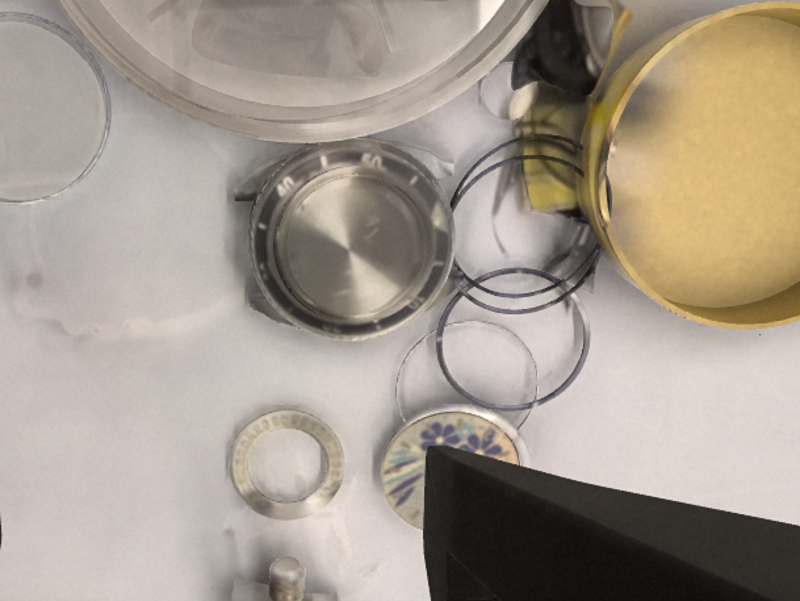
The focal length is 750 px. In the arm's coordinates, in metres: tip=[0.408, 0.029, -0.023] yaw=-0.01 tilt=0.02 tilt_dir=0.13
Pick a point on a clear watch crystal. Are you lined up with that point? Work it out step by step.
Clear watch crystal: at (40, 95)
Where the gripper would land: (241, 342)
Offset right in the image ~ -0.036 m
Offset up in the image ~ 0.050 m
Image right, in the arm's axes = (cos(yaw), sin(yaw)) = (cos(-0.01), sin(-0.01)) = (1.000, -0.010)
Image up, in the arm's axes = (-sin(yaw), cos(yaw)) = (0.010, 1.000)
Move = offset right * image right + offset up * image up = -0.036 * (1.000, -0.010) + 0.050 * (0.010, 1.000) = (-0.035, 0.050) m
Goal = tip + move = (0.408, 0.029) + (-0.035, 0.050) = (0.373, 0.079) m
Length of the move = sqrt((-0.035)**2 + 0.050**2) = 0.061 m
Lined up (within 0.02 m)? 0.061 >= 0.02, so no
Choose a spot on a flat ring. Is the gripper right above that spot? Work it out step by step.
Flat ring: at (268, 420)
Where the gripper would land: (241, 342)
Offset right in the image ~ 0.006 m
Offset up in the image ~ -0.016 m
Image right, in the arm's axes = (cos(yaw), sin(yaw)) = (cos(-0.01), sin(-0.01)) = (1.000, -0.010)
Image up, in the arm's axes = (-sin(yaw), cos(yaw)) = (0.010, 1.000)
Move = offset right * image right + offset up * image up = 0.006 * (1.000, -0.010) + (-0.016) * (0.010, 1.000) = (0.006, -0.016) m
Goal = tip + move = (0.408, 0.029) + (0.006, -0.016) = (0.414, 0.013) m
Length of the move = sqrt(0.006**2 + (-0.016)**2) = 0.017 m
Lined up (within 0.02 m)? 0.017 < 0.02, so yes
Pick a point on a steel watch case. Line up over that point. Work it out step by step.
Steel watch case: at (315, 240)
Where the gripper would land: (241, 342)
Offset right in the image ~ 0.015 m
Offset up in the image ~ 0.023 m
Image right, in the arm's axes = (cos(yaw), sin(yaw)) = (cos(-0.01), sin(-0.01)) = (1.000, -0.010)
Image up, in the arm's axes = (-sin(yaw), cos(yaw)) = (0.010, 1.000)
Move = offset right * image right + offset up * image up = 0.015 * (1.000, -0.010) + 0.023 * (0.010, 1.000) = (0.015, 0.023) m
Goal = tip + move = (0.408, 0.029) + (0.015, 0.023) = (0.423, 0.052) m
Length of the move = sqrt(0.015**2 + 0.023**2) = 0.027 m
Lined up before moving (within 0.02 m)? 0.027 >= 0.02, so no
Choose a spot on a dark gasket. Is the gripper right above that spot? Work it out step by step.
Dark gasket: at (449, 305)
Where the gripper would land: (241, 342)
Offset right in the image ~ 0.042 m
Offset up in the image ~ 0.008 m
Image right, in the arm's axes = (cos(yaw), sin(yaw)) = (cos(-0.01), sin(-0.01)) = (1.000, -0.010)
Image up, in the arm's axes = (-sin(yaw), cos(yaw)) = (0.010, 1.000)
Move = offset right * image right + offset up * image up = 0.042 * (1.000, -0.010) + 0.008 * (0.010, 1.000) = (0.042, 0.008) m
Goal = tip + move = (0.408, 0.029) + (0.042, 0.008) = (0.450, 0.037) m
Length of the move = sqrt(0.042**2 + 0.008**2) = 0.043 m
Lined up (within 0.02 m)? 0.043 >= 0.02, so no
